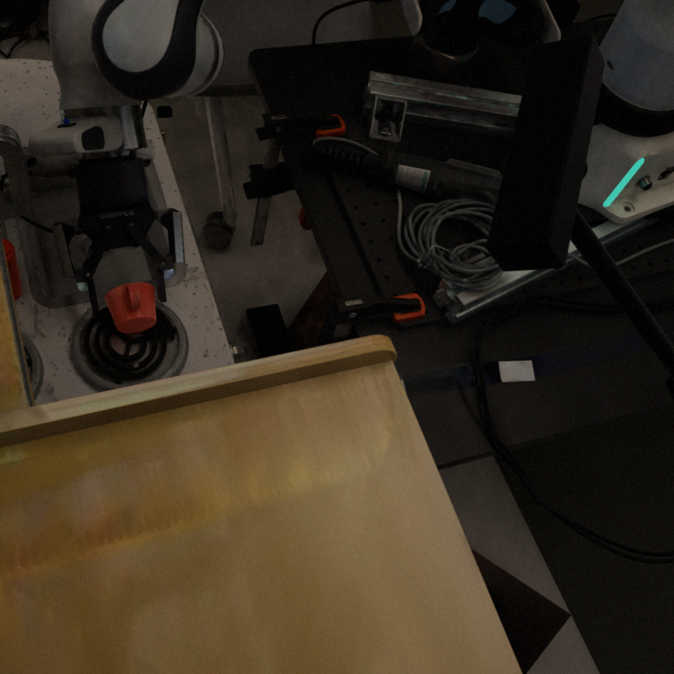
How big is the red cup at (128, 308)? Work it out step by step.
Physical size ≈ 5.1 cm
Edge pixels: (110, 313), (155, 302)
Size in pixels = √((155 - 110)² + (313 - 302)²) = 46 px
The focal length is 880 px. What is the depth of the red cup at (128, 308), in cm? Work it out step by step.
Distance from the camera = focal length × physical size / size in pixels = 880 × 5.1 / 46 = 97.6 cm
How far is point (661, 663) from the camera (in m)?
1.532
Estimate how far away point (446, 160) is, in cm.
107.0
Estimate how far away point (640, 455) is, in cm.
173.9
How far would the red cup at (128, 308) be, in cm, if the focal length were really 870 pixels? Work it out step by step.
Distance from the camera = focal length × physical size / size in pixels = 870 × 5.1 / 46 = 96.5 cm
